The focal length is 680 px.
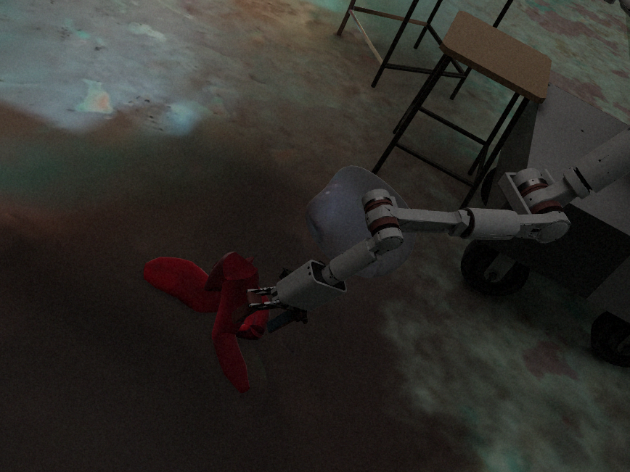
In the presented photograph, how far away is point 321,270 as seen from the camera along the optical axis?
43.69 inches

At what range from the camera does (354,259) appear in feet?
3.50

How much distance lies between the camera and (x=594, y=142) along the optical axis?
1.68m

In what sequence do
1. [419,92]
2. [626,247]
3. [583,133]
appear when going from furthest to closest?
[419,92], [583,133], [626,247]

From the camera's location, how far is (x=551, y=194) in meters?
1.21

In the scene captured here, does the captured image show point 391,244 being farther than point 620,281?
No

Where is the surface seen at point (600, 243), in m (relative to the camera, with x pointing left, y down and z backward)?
(-0.613, 0.016, -1.450)

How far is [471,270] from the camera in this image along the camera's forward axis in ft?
5.65

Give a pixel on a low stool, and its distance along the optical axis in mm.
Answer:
(528, 83), 1688 mm

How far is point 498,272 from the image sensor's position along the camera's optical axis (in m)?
1.65

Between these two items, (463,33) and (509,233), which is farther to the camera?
(463,33)

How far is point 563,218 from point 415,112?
2.301 feet

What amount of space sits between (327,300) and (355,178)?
23.81 inches

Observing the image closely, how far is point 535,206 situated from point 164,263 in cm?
71.2

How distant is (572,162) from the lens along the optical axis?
1.56m

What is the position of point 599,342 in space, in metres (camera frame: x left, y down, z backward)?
(-0.720, 0.270, -1.705)

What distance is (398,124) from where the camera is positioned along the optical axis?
83.30 inches

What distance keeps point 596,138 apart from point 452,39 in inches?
17.31
